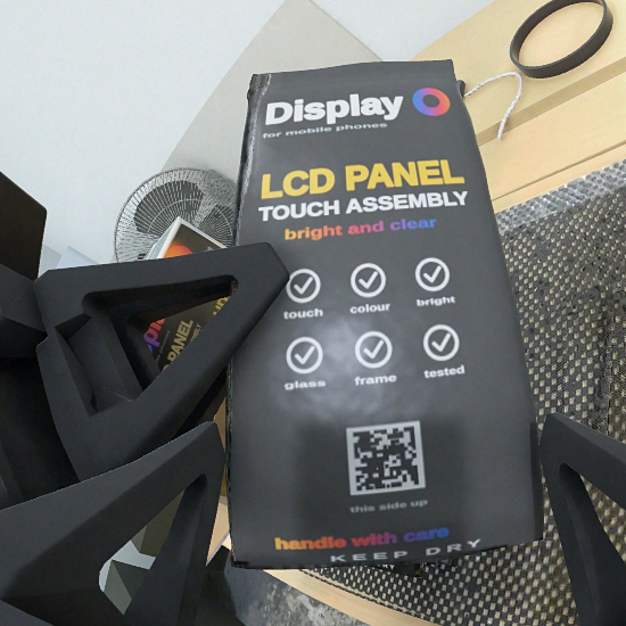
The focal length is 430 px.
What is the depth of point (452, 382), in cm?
12.2
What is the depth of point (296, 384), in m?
0.12
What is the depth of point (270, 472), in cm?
11.2
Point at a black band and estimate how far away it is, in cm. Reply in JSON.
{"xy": [607, 24], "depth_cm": 34.6}
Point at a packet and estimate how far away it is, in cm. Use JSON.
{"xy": [419, 397], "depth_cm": 12.0}
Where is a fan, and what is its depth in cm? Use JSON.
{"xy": [186, 200], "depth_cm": 113.4}
